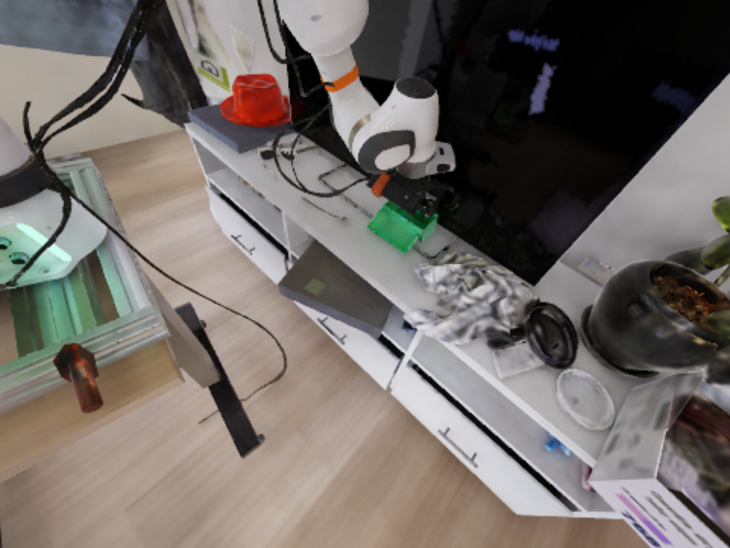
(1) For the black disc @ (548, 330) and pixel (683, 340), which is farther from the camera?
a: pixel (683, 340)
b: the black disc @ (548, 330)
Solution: b
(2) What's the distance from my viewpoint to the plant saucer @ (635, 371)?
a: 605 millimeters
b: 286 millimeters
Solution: a
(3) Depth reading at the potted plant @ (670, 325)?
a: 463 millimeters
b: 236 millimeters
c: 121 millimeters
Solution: a
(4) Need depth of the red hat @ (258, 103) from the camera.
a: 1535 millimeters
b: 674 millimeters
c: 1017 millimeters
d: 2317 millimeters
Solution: c
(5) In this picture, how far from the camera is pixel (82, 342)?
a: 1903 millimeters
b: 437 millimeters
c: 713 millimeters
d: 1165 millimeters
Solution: b
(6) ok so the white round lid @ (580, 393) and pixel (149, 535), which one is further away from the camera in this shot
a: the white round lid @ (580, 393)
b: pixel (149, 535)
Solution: b
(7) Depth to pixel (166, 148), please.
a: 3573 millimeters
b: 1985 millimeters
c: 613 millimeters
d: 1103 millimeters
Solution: b
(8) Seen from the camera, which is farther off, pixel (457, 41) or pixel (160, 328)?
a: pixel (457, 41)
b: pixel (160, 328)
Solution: a
